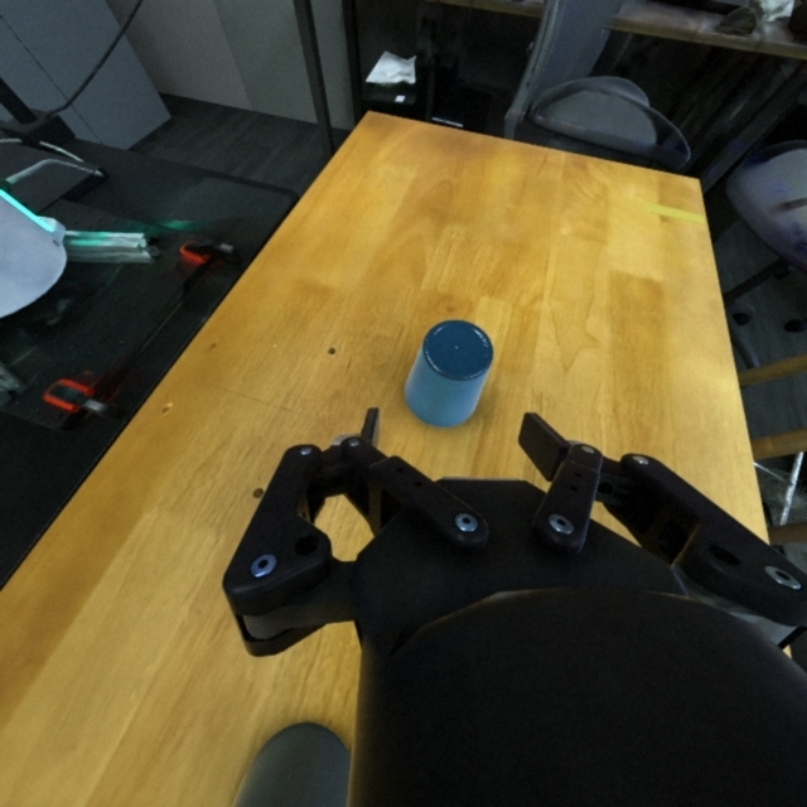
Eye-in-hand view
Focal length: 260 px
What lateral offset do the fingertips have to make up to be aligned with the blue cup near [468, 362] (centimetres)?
2.1 centimeters to the right
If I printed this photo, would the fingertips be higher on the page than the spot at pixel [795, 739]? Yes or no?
Yes
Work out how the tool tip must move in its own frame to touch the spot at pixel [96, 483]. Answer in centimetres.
30.4 centimeters to the left, 8.6 centimeters down, 3.6 centimeters forward
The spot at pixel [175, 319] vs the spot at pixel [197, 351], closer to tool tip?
The spot at pixel [197, 351]
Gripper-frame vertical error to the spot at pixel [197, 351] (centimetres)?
1.0 centimeters up
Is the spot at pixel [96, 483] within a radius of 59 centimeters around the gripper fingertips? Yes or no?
Yes
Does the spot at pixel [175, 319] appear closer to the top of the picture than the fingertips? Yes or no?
Yes
